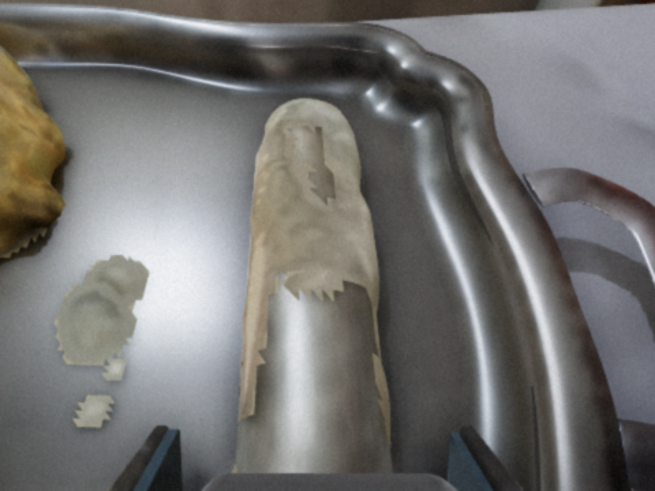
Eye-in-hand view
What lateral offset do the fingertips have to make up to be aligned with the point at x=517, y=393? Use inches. Right by 2.6 in.
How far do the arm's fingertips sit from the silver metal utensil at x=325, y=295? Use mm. 48 mm.
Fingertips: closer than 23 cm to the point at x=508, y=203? Yes.
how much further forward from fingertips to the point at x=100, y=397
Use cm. 2.6 cm.
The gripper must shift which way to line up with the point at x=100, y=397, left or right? Left.
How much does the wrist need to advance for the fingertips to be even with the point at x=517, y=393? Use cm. 2.1 cm.
